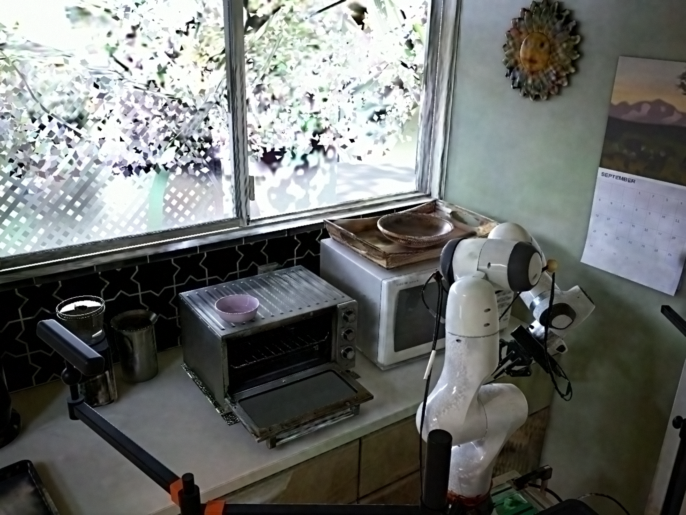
**Give the depth of the metal container seen at (141, 323) relative to the camera.
Options: 465 cm | 183 cm | 292 cm | 115 cm**
183 cm

**Give me the range from the camera to point (660, 67).
Options: 162 cm | 80 cm**
162 cm

**Give the 3D distance separating the metal container seen at (141, 323) and point (660, 67).
Options: 161 cm | 90 cm**
161 cm

**Can you tell how far the brown bowl seen at (431, 227) is from the camera?
Options: 52 cm | 210 cm | 104 cm | 26 cm**
210 cm

**Where along the depth axis is point (6, 338), counting from the camera?
Options: 91 cm | 168 cm**
168 cm

**Can you tell how far point (481, 166) is from the camera?
Options: 389 cm | 679 cm | 223 cm**
223 cm

